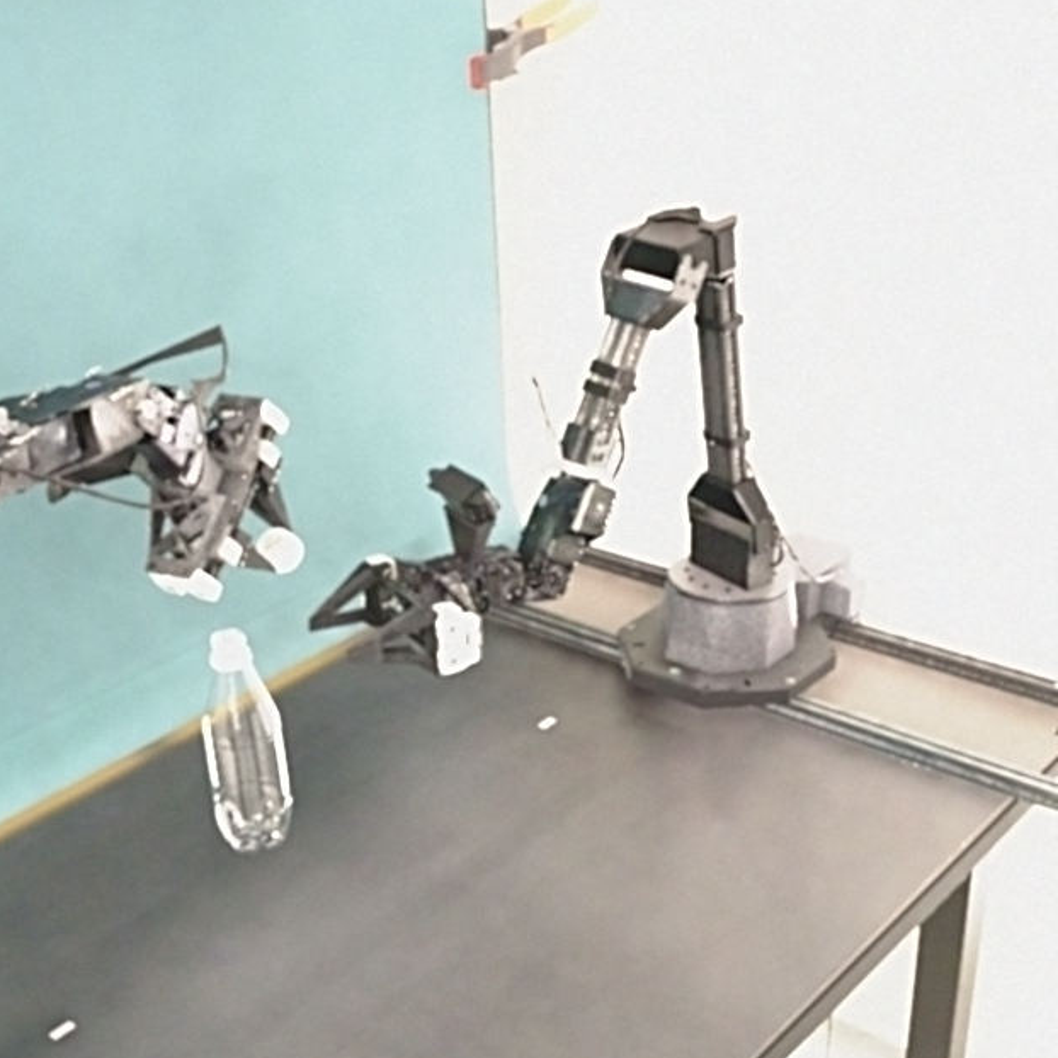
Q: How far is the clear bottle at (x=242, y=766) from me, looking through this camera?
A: ~1.2 m.
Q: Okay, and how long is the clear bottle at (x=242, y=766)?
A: ~0.2 m.
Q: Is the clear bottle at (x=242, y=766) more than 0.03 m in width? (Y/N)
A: Y.
